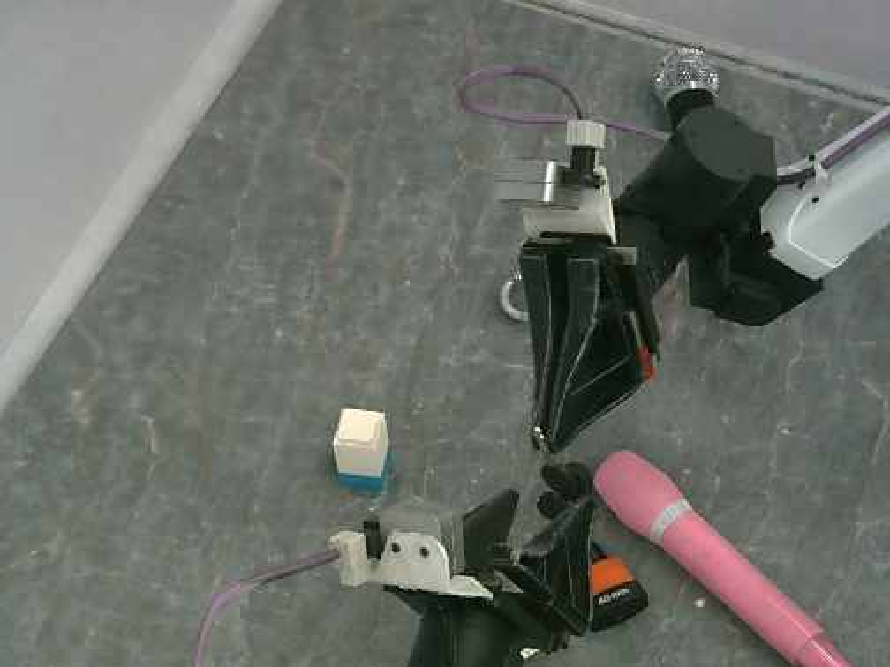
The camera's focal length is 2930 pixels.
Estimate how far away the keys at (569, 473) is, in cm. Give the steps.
True size ≈ 3.3 cm
Opposite edges: (542, 475), (593, 473)
Size in the image = sqrt((593 - 542)^2 + (475 - 473)^2) = 51 px
Depth = focal length * true size / size in the image = 2930 * 3.3 / 51 = 189.6 cm
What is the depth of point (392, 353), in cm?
222.8
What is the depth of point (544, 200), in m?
1.765
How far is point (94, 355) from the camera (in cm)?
226.0
